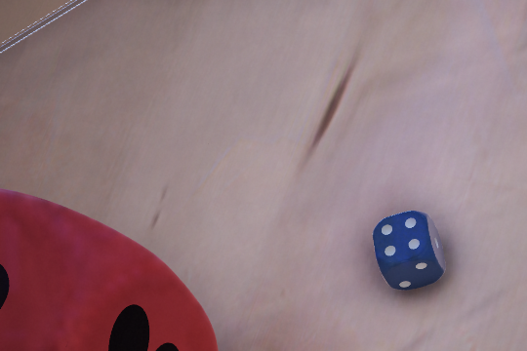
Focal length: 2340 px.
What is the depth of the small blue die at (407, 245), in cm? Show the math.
Physical size ≈ 1.8 cm
Edge pixels: (399, 213), (418, 287)
Apparent size = √((418 - 399)² + (287 - 213)²) = 76 px
Distance = focal length · physical size / apparent size = 2340 · 1.8 / 76 = 55.4 cm
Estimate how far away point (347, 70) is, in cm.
60.0
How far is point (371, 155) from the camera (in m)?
0.58
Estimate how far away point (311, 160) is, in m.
0.59
